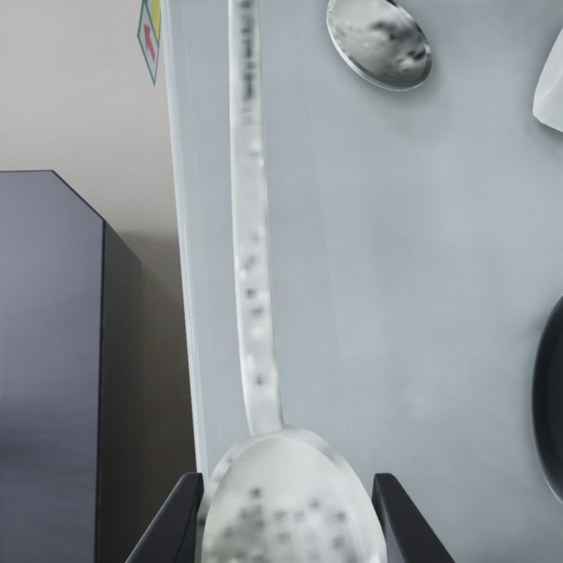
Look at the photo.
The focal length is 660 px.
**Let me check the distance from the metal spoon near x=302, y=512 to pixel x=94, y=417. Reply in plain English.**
The distance is about 633 mm.

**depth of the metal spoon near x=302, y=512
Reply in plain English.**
Estimated at 110 mm.

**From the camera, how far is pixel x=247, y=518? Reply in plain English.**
Its depth is about 110 mm.

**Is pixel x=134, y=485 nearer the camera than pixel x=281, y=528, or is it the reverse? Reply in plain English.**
pixel x=281, y=528

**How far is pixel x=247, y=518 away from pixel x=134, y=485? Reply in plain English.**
Estimated: 806 mm.

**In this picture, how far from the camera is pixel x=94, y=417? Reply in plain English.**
It's roughly 700 mm from the lens.

